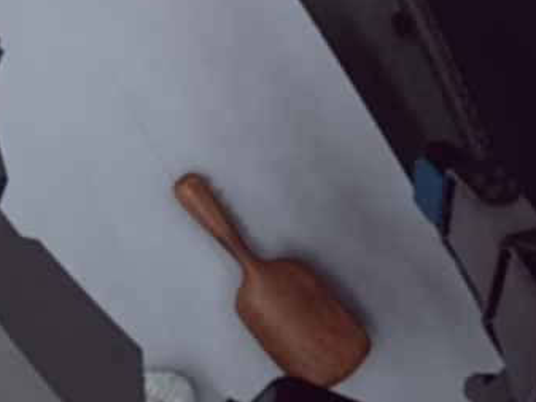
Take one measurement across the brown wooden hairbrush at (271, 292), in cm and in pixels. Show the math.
Real size ≈ 24.1 cm
Opposite edges: (173, 186), (349, 376)
Size in the image = √((349 − 173)² + (376 − 186)²) = 259 px
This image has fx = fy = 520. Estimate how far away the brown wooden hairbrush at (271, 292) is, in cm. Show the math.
Depth = focal length × real size / size in the image = 520 × 24.1 / 259 = 48.4 cm
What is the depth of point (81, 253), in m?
0.50
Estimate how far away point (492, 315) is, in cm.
15.3
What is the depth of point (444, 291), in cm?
49.7
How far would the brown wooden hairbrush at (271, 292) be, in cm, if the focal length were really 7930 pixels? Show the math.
Depth = focal length × real size / size in the image = 7930 × 24.1 / 259 = 737.9 cm
